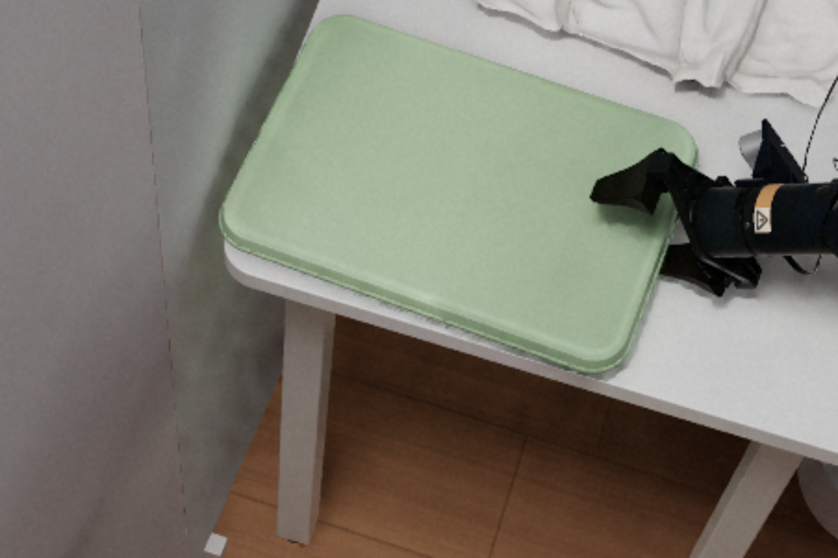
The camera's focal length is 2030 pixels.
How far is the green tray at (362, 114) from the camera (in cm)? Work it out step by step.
Actual size ≈ 36.7 cm
Edge pixels: (267, 118), (663, 259)
Size in pixels = √((663 - 267)² + (259 - 118)²) = 420 px
Distance from the camera = focal length × actual size / size in pixels = 2030 × 36.7 / 420 = 177.4 cm
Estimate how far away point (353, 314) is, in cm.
173.0
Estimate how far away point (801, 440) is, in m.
1.680
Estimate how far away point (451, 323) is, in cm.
169.5
